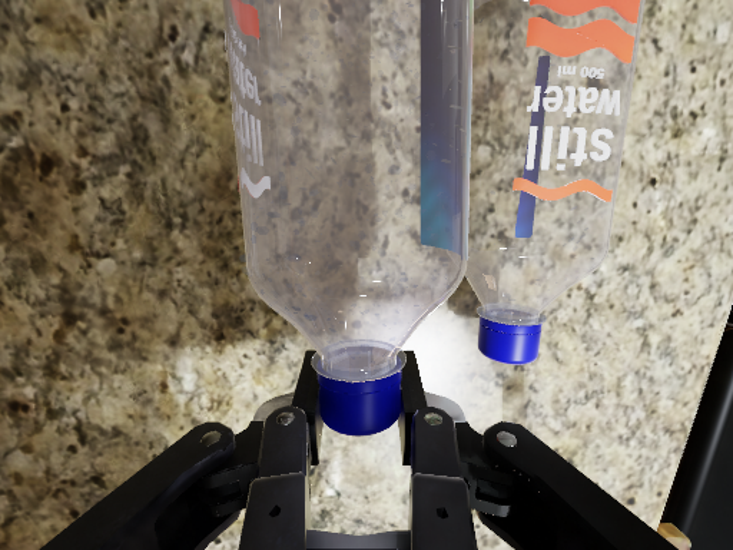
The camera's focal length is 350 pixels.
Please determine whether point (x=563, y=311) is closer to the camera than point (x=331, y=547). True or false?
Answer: False.
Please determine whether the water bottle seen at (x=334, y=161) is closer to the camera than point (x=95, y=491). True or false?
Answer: True.
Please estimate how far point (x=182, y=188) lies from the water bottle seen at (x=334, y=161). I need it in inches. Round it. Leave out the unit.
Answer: 5
